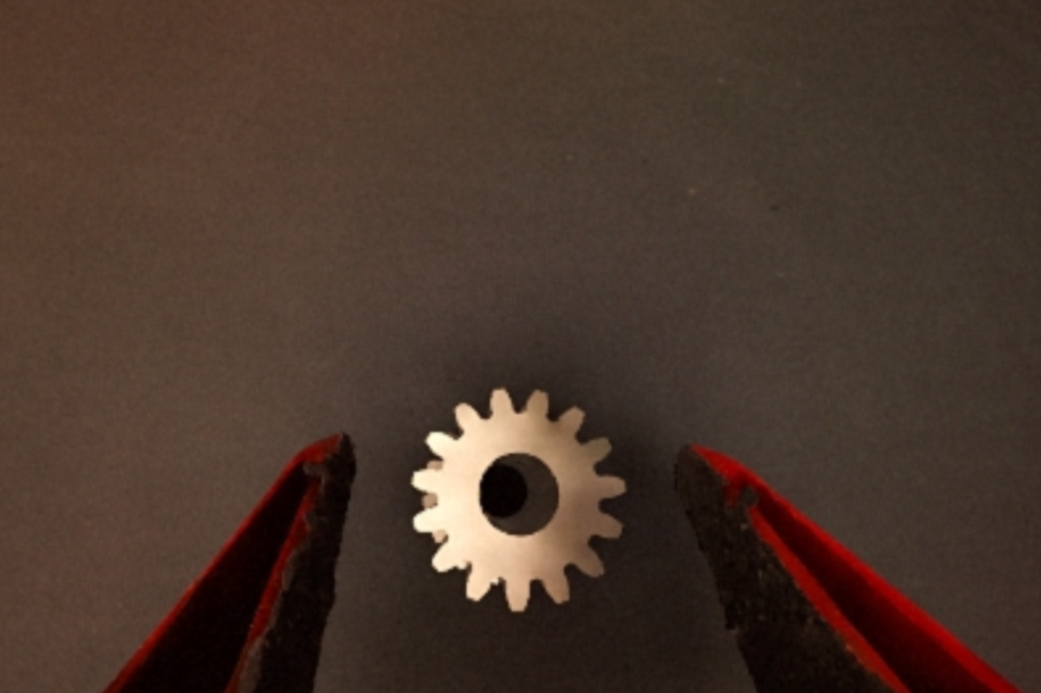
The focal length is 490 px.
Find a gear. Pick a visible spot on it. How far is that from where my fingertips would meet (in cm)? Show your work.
Where the fingertips would meet: at (517, 470), depth ~ 10.3 cm
Gear: at (565, 457), depth ~ 9.7 cm
Forward = object depth - fingertip depth = 9.7 - 10.3 = -0.6 cm
Right of the fingertips ~ 0.9 cm
Down from the fingertips ~ -0.3 cm
Distance = sqrt(forward**2 + right**2 + down**2) = sqrt((-0.6)**2 + 0.9**2 + (-0.3)**2) = 1.1 cm
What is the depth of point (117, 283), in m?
0.160
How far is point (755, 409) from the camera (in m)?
0.151
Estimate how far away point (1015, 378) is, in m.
0.154
